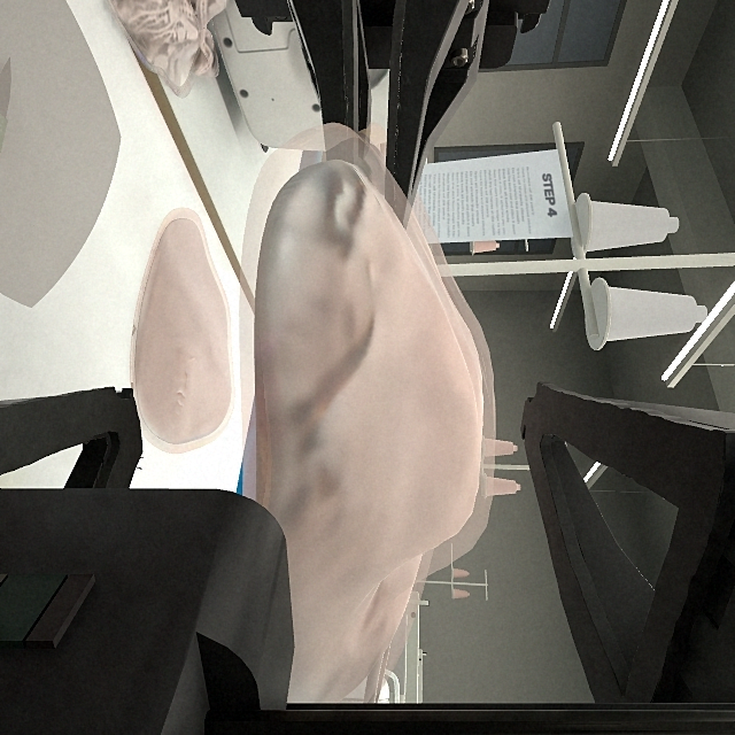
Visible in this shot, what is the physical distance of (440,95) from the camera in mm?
174

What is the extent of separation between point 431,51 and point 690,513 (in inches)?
4.80

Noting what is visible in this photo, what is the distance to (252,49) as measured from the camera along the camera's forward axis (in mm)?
547

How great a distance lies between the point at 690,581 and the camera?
65mm

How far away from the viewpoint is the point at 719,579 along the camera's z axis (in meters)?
0.064

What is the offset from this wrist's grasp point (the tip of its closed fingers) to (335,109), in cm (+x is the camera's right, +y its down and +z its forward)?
(0.0, -7.8, 1.5)

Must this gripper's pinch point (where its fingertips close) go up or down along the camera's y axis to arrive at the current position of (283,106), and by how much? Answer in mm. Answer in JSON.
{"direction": "up", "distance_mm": 302}

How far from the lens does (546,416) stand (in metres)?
0.110

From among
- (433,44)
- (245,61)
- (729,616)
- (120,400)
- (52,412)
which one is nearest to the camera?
(729,616)

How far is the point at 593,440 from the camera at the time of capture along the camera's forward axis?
87 mm

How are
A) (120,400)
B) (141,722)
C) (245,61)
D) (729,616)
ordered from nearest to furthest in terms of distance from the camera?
(141,722), (729,616), (120,400), (245,61)

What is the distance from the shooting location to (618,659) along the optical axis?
0.278 ft

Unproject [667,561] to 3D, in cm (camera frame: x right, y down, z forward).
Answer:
(3.9, 2.5, 6.9)

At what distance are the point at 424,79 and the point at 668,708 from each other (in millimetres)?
137

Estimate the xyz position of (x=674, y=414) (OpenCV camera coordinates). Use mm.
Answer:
(42, 6, 74)

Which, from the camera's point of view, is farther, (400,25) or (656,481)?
(400,25)

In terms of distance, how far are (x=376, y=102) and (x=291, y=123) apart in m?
0.102

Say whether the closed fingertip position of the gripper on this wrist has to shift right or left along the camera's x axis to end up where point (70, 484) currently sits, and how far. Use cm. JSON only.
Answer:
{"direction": "left", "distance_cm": 5.2}

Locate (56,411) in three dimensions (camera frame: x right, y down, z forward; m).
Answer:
(-0.053, 0.008, 0.091)

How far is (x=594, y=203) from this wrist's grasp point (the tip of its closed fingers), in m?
0.713

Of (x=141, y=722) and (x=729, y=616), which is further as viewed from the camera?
(x=729, y=616)

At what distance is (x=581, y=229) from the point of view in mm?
735

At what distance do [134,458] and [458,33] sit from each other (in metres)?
0.148

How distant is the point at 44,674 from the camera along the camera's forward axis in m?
0.029

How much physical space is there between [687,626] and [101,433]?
10.3cm

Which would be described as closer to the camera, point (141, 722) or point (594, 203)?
point (141, 722)
